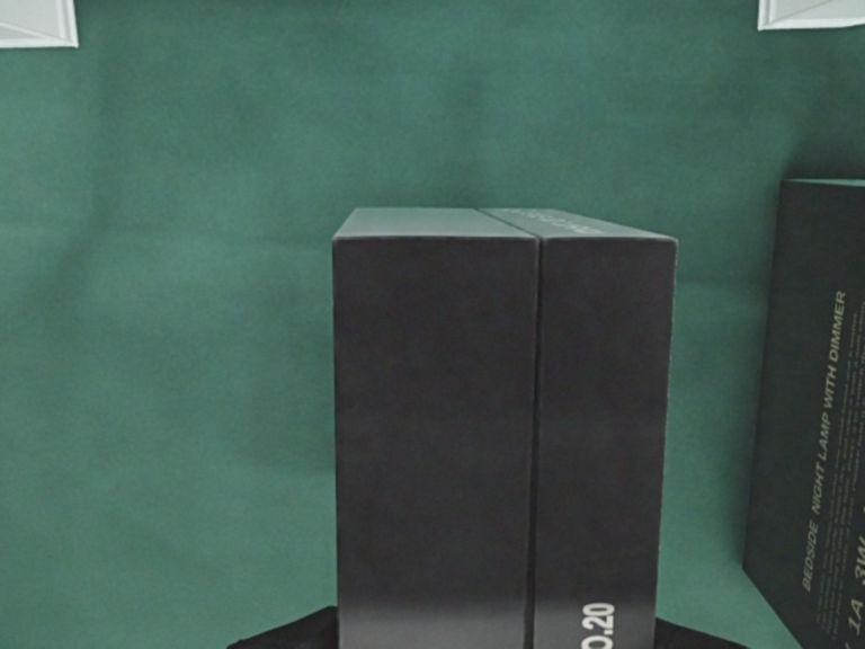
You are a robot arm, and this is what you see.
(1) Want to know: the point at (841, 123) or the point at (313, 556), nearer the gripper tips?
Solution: That would be the point at (313, 556).
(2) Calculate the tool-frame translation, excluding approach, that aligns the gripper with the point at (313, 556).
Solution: The sideways and vertical offset from the gripper's axis to the point at (313, 556) is 5.2 cm left and 6.4 cm down.
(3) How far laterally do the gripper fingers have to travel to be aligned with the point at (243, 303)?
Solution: 7.3 cm left to line up with the point at (243, 303).
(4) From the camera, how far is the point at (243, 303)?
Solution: Close to 26.7 cm.
